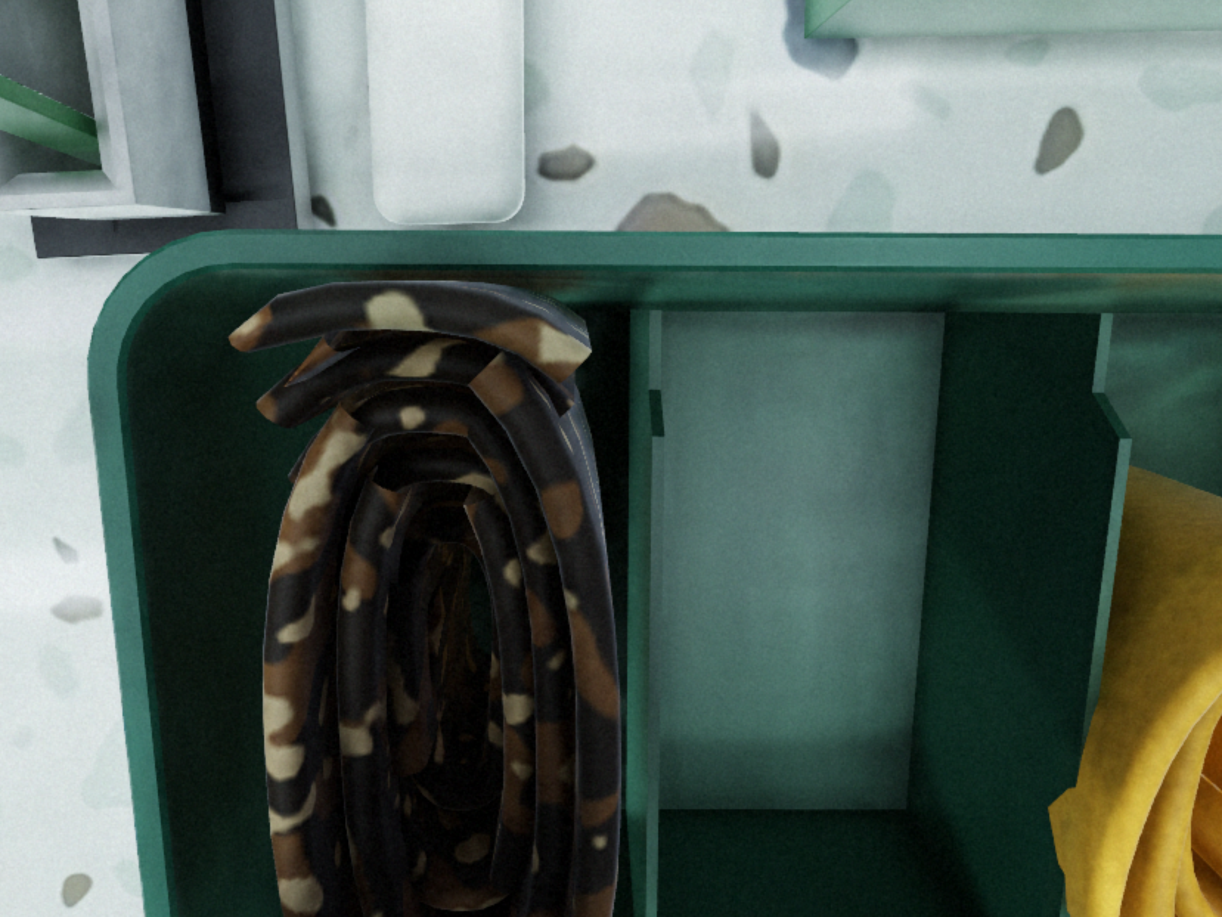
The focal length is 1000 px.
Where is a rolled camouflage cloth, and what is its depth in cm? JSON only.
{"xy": [481, 790], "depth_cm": 12.8}
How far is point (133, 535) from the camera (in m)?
0.11
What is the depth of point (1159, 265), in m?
0.11
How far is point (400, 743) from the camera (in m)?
0.12
